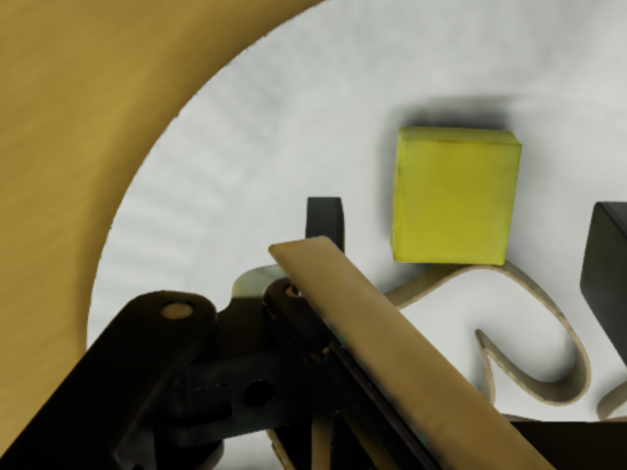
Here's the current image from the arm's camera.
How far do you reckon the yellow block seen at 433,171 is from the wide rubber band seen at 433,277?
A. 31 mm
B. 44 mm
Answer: A
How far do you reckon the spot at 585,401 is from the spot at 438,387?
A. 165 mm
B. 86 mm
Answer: A
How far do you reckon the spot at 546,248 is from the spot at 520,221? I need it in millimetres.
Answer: 11 mm
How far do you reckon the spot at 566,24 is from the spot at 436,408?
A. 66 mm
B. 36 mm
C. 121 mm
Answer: C
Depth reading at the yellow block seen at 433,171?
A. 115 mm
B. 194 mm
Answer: B
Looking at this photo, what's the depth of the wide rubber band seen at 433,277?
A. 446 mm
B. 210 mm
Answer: B
